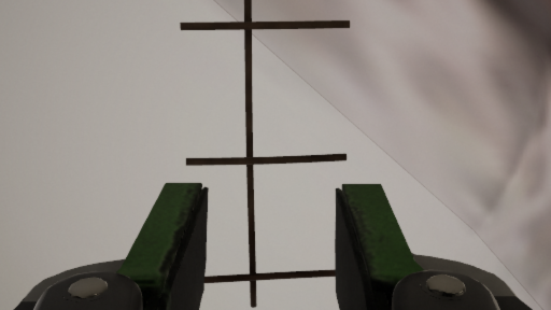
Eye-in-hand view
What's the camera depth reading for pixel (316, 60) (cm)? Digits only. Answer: 24.5
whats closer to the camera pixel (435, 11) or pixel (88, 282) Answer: pixel (88, 282)
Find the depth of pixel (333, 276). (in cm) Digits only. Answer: 26.9
